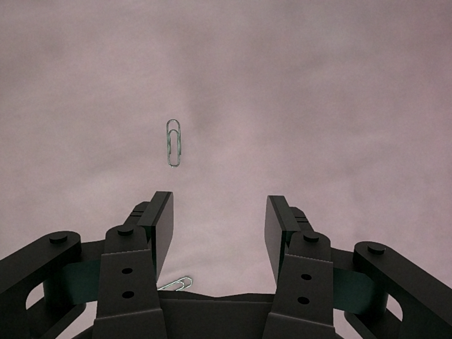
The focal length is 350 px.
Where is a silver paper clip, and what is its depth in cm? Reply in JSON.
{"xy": [168, 134], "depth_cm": 20.2}
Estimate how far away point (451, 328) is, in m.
0.075
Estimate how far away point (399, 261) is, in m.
0.100
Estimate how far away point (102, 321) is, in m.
0.062
